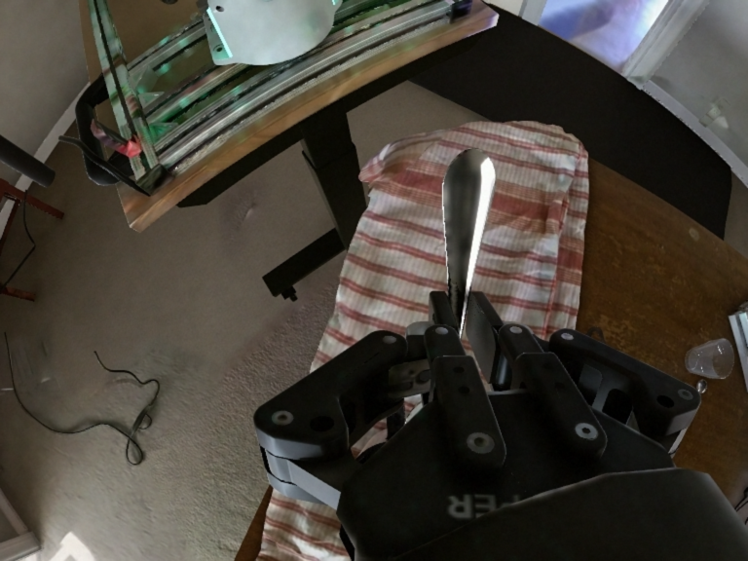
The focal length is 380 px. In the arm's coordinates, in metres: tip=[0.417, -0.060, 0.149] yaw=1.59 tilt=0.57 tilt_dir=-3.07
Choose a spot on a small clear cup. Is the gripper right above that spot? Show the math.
Small clear cup: pixel (696, 361)
Going straight down, the gripper lands at: (421, 338)
Gap right in the picture ≈ 0.365 m
Gap up in the picture ≈ -0.048 m
Picture right, in the arm's axes = (cos(yaw), sin(yaw)) = (cos(1.59), sin(1.59)) = (-0.019, 1.000)
Picture up, in the arm's axes = (-sin(yaw), cos(yaw)) = (-1.000, -0.019)
Move = gap right * picture right + gap up * picture up = 0.365 * (-0.019, 1.000) + (-0.048) * (-1.000, -0.019) = (0.041, 0.366) m
New position = tip + move = (0.417, -0.060) + (0.041, 0.366) = (0.458, 0.306) m
Length of the move = sqrt(0.041^2 + 0.366^2) = 0.368 m
Lined up (within 0.02 m)? 0.368 >= 0.02, so no
